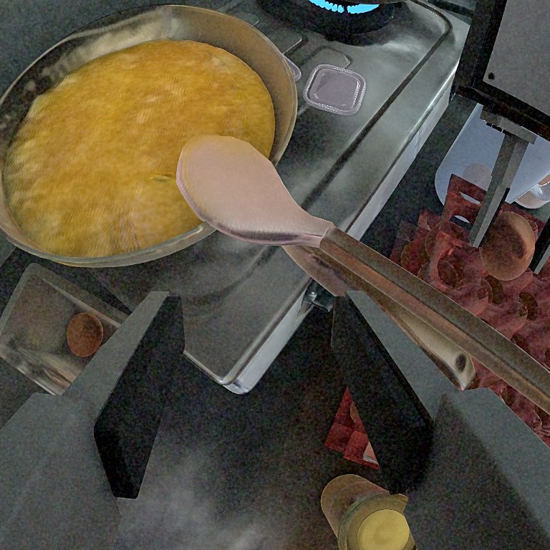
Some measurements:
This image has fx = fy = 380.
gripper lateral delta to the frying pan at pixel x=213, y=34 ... Left by 4.0cm
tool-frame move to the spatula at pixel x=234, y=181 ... Left by 1.2cm, up by 2.2cm and forward by 17.3cm
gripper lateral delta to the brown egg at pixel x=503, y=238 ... Right by 15.9cm
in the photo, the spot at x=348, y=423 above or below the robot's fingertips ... Below
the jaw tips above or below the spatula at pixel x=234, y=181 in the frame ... Below
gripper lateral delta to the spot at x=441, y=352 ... Right by 10.8cm
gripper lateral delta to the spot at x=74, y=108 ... Left by 17.3cm
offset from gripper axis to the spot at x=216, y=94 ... Left by 3.2cm and up by 9.9cm
